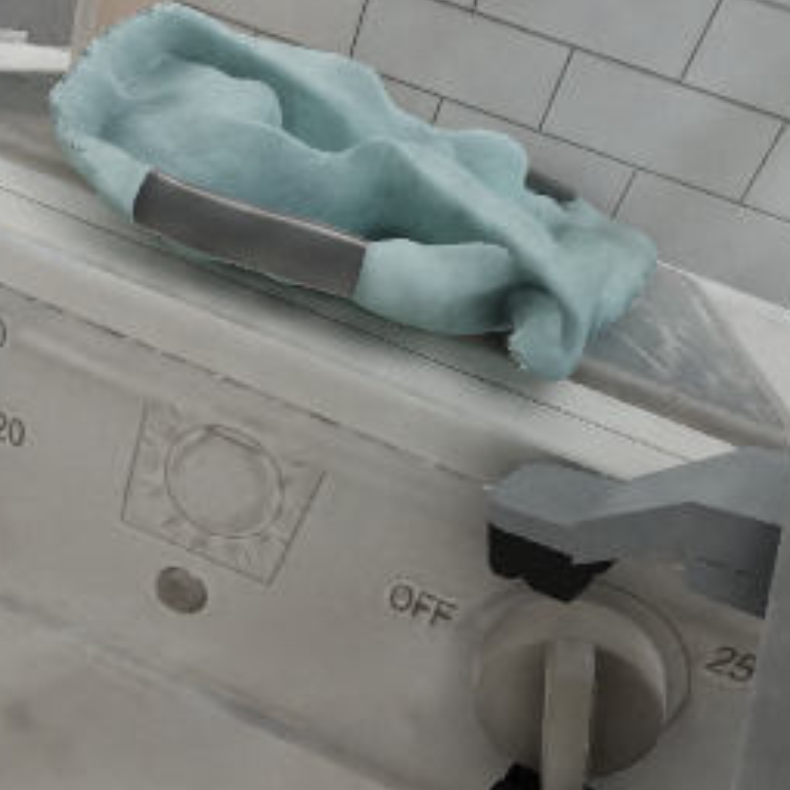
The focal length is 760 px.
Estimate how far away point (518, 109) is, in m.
0.353
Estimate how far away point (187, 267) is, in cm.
16.5
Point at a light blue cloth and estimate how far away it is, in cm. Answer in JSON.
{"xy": [429, 227], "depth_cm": 16.8}
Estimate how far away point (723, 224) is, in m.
0.350
